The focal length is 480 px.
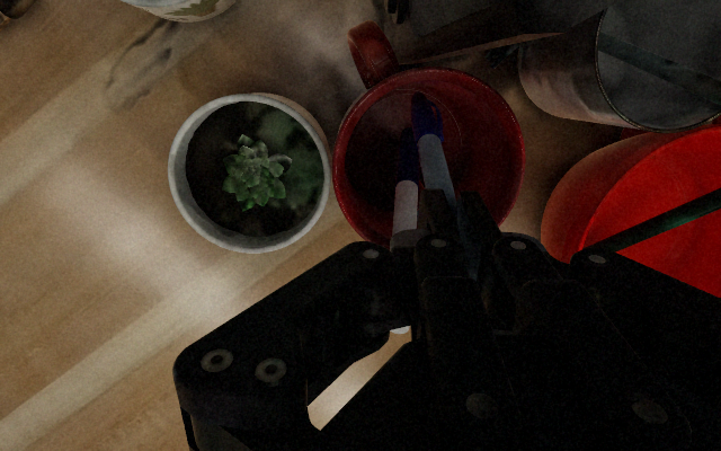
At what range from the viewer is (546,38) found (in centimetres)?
23.4

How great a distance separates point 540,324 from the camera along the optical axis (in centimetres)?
9.5

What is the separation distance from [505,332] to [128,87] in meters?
0.260

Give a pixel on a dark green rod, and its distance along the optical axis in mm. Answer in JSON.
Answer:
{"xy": [683, 214], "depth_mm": 258}

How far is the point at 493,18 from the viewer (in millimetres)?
129

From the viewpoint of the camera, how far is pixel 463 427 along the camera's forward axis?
6.8 centimetres

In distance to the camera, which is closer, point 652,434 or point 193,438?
point 652,434

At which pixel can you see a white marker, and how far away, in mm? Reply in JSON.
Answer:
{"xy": [403, 199], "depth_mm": 234}

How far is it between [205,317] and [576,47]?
264 millimetres

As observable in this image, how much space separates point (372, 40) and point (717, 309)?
165 mm

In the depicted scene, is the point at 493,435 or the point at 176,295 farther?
the point at 176,295

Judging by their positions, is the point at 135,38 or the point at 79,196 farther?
the point at 79,196

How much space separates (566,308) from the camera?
0.307 ft

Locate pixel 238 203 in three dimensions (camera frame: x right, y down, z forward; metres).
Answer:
(-0.065, -0.012, 0.253)

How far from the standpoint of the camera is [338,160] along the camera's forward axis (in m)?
0.212

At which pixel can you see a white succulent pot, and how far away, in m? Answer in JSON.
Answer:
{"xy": [249, 185], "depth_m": 0.244}

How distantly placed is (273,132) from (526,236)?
6.07 inches

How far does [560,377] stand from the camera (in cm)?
8.6

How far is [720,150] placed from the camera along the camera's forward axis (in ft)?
0.875

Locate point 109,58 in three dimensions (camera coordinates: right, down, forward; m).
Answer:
(-0.142, -0.095, 0.269)
